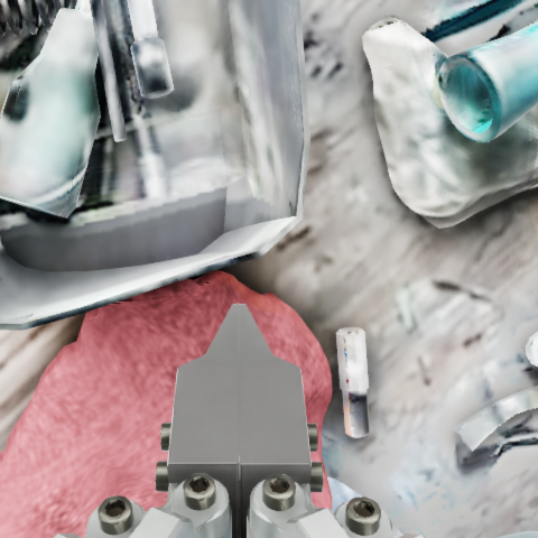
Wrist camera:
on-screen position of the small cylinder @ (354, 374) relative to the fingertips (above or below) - Below
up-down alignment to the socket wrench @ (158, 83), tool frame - 17 millimeters up
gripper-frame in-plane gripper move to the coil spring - 84 millimeters left, then 45 millimeters up
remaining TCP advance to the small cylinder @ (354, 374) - 93 millimeters
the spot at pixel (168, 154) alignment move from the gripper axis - 30 millimeters left, then 14 millimeters down
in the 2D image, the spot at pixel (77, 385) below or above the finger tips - Below
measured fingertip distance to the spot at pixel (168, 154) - 138 millimeters
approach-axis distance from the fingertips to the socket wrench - 135 millimeters
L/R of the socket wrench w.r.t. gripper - Left
